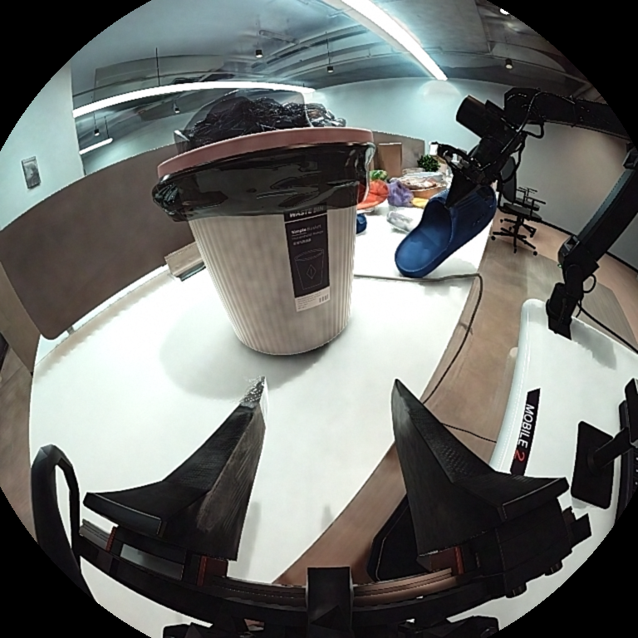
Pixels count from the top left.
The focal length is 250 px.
Question: Could you tell me the side and height adjustment to line the gripper up with the slipper at <465, 225>?
Answer: right 26.0 cm, up 3.0 cm

Question: Could you tell me the side and height adjustment to line the gripper up with the black garbage bag at <313, 188>?
Answer: left 0.9 cm, up 7.6 cm

Question: Could you tell me the side and height adjustment to line the gripper up with the spot at <280, 256>?
Answer: left 4.1 cm, up 1.3 cm

Question: gripper has to go right for the spot at <439, 344>?
Answer: yes

